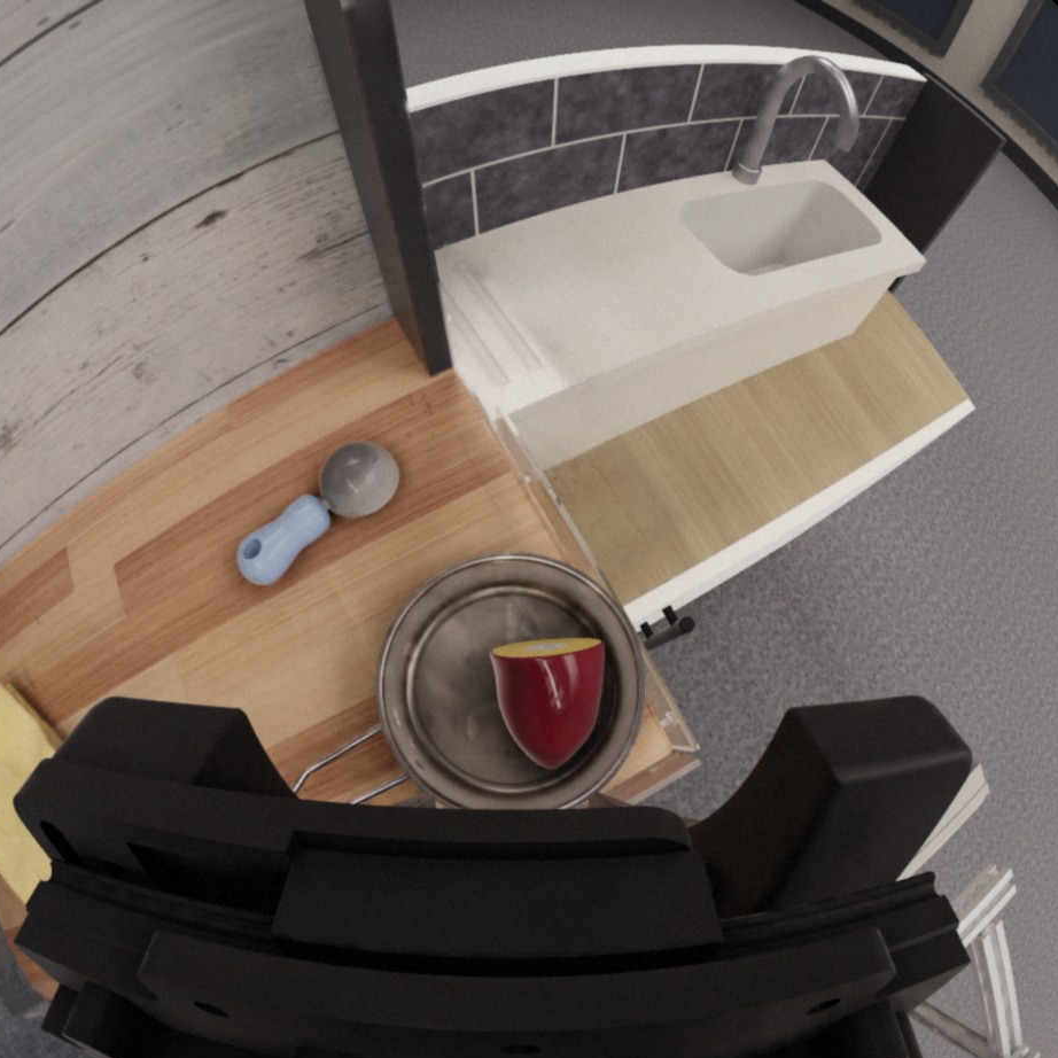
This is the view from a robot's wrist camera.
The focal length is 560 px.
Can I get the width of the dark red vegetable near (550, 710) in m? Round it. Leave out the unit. 0.04
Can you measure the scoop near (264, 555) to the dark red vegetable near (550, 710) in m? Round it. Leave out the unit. 0.13
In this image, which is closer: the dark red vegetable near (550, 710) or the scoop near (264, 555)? dark red vegetable
